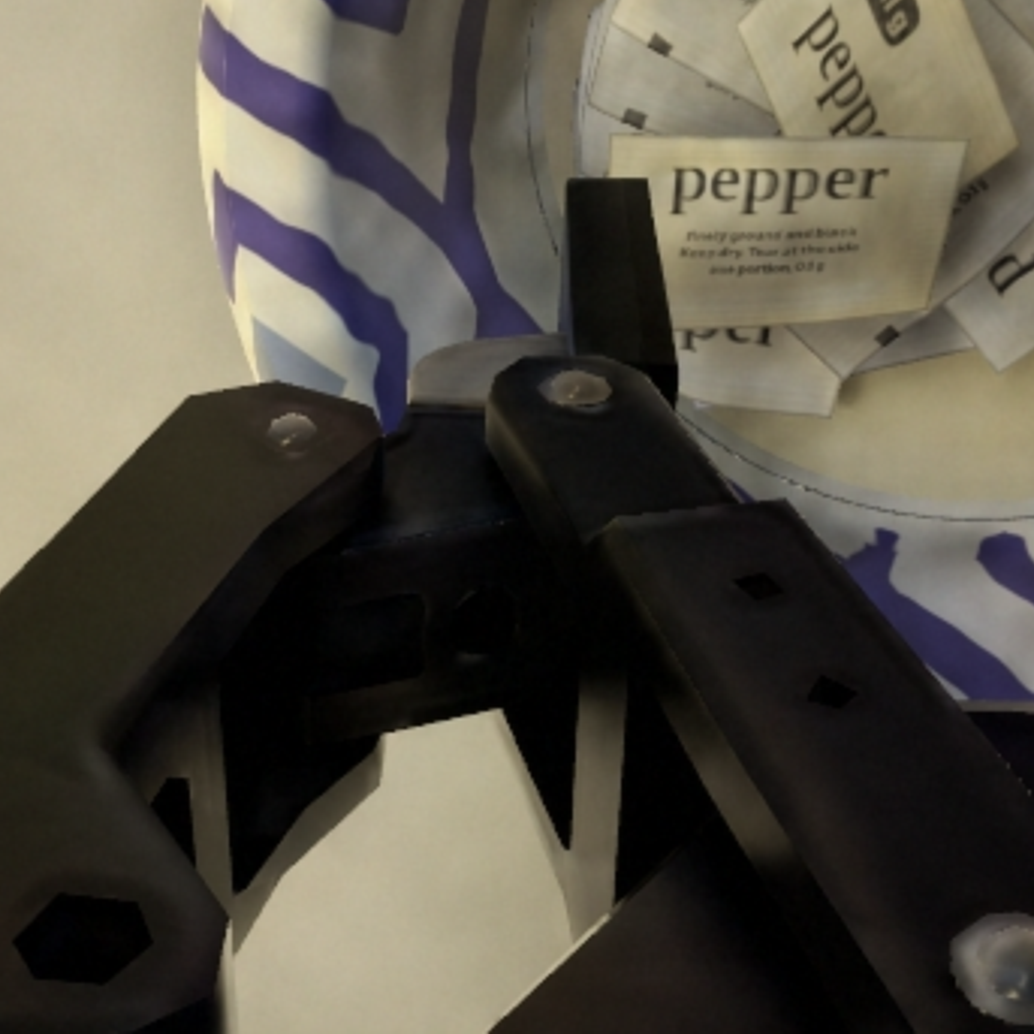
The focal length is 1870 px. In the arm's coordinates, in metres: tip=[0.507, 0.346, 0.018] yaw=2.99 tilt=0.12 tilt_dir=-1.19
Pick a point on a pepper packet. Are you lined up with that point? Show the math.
Pepper packet: pixel (773, 230)
Spot straight below the gripper: (839, 217)
Error right in the image ≈ -0.006 m
Error up in the image ≈ -0.002 m
Image right, in the arm's axes = (cos(yaw), sin(yaw)) = (cos(2.99), sin(2.99)) = (-0.989, 0.151)
Image up, in the arm's axes = (-sin(yaw), cos(yaw)) = (-0.151, -0.989)
Move = error right * image right + error up * image up = -0.006 * (-0.989, 0.151) + (-0.002) * (-0.151, -0.989) = (0.006, 0.001) m
Goal = tip + move = (0.507, 0.346) + (0.006, 0.001) = (0.513, 0.347) m
Length of the move = sqrt(0.006^2 + 0.001^2) = 0.006 m
Lined up (within 0.02 m)? 0.006 < 0.02, so yes
